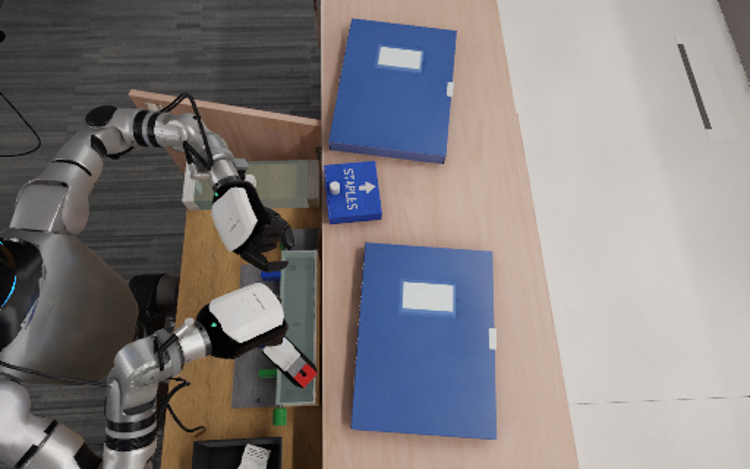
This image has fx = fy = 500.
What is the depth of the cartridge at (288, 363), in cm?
81.0
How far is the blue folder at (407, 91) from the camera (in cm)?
103.1
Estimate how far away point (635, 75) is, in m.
1.27
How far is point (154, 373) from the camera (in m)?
0.62
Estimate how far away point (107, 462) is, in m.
0.65
